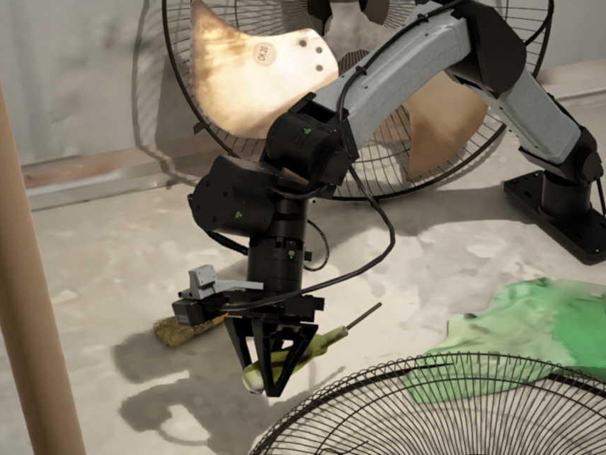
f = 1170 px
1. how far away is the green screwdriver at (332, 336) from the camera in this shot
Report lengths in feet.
4.0 feet.
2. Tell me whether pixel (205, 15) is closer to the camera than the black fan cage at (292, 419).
No.
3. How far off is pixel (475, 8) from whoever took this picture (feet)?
4.0 feet.
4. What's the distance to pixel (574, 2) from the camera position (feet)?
6.1 feet.
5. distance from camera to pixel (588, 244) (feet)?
5.0 feet.
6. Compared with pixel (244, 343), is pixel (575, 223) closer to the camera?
No.
